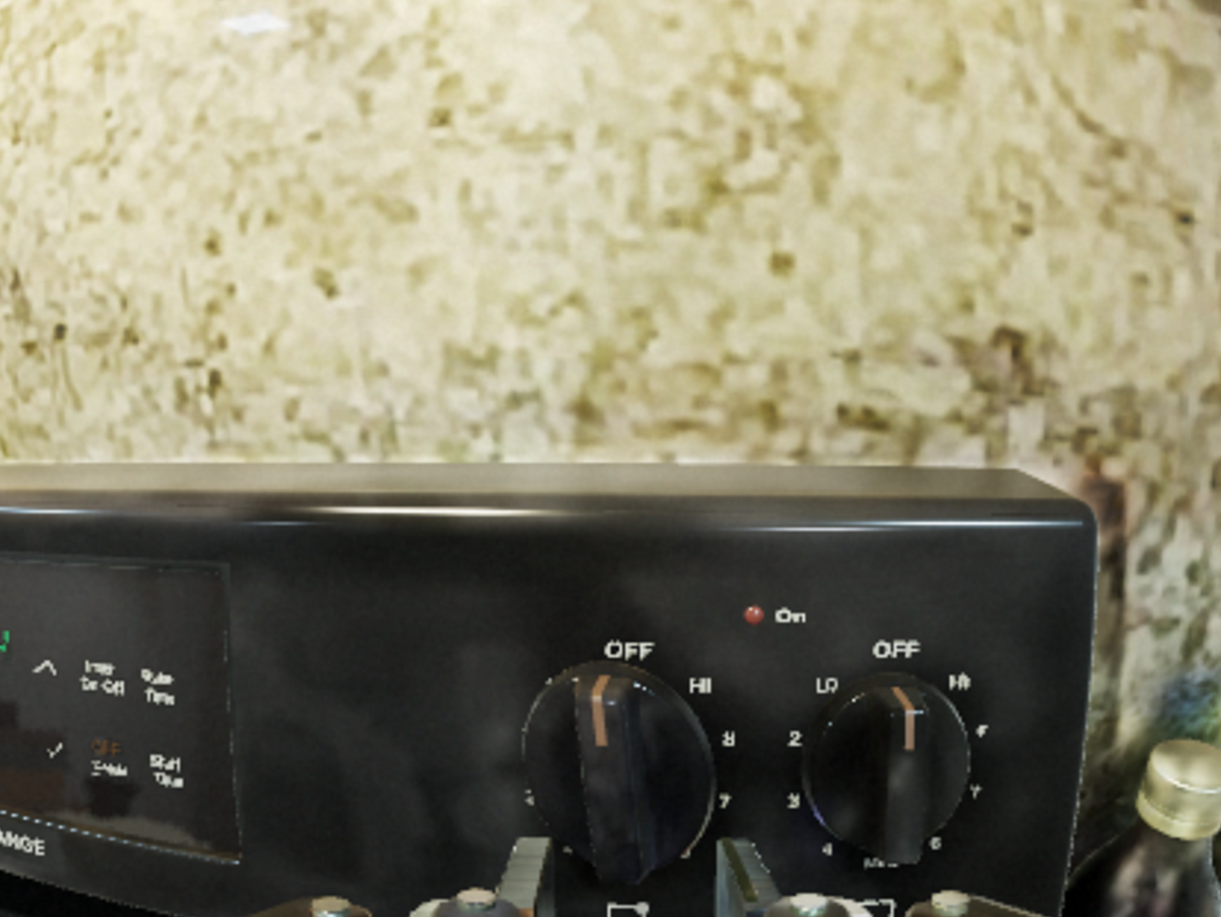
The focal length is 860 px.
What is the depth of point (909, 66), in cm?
25.6
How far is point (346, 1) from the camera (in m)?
0.259
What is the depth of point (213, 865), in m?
0.233
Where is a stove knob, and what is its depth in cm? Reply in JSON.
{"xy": [600, 794], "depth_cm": 19.7}
